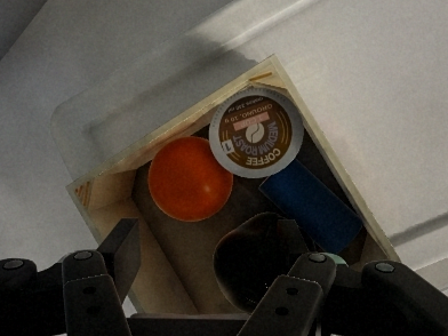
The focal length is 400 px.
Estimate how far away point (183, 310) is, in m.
0.251
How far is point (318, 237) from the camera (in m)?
0.228
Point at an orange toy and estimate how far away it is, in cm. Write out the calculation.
Pixel: (199, 174)
Edge pixels: (163, 146), (213, 214)
Apparent size = √((213 − 163)² + (214 − 146)²) = 84 px
Real size ≈ 4.8 cm
Depth = focal length × real size / apparent size = 400 × 4.8 / 84 = 22.9 cm
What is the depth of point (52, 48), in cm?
40.5
